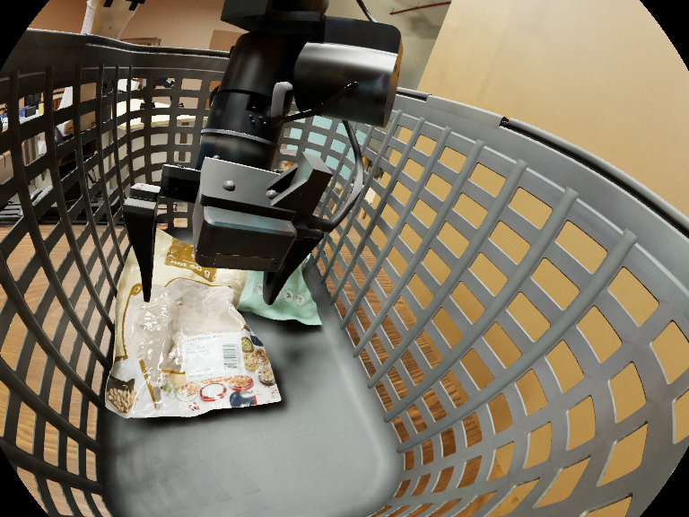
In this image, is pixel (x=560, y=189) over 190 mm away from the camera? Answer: Nope.
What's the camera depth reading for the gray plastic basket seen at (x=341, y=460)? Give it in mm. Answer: 172 mm.
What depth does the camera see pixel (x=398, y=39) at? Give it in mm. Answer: 121 mm.
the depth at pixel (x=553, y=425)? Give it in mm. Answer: 76 mm.
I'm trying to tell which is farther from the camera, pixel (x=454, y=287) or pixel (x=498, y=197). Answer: Pixel (x=454, y=287).
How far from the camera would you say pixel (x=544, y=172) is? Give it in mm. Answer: 113 mm.
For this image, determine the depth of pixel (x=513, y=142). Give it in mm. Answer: 129 mm.
